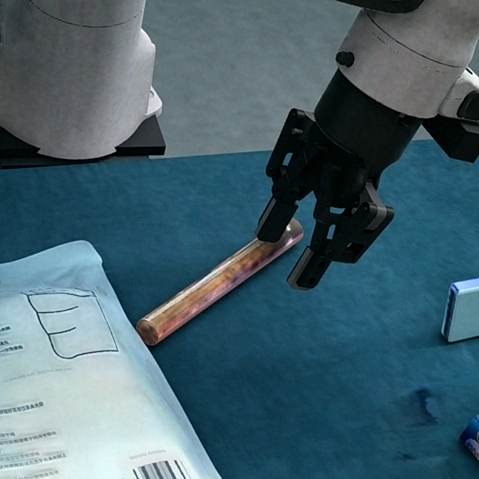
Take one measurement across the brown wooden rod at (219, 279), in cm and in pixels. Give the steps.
Physical size ~ 2.4 cm
Edge pixels: (212, 269), (228, 292)
Size in the image = sqrt((228 - 212)**2 + (292 - 269)**2) = 28 px
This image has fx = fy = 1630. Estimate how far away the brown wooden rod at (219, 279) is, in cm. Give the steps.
Distance = focal length * physical size / size in the image = 1630 * 2.4 / 28 = 139.7 cm
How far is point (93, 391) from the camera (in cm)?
125.0
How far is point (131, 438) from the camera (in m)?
1.225
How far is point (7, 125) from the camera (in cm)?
150.0
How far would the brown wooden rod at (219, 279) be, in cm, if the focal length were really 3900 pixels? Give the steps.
Distance = focal length * physical size / size in the image = 3900 * 2.4 / 28 = 334.3 cm
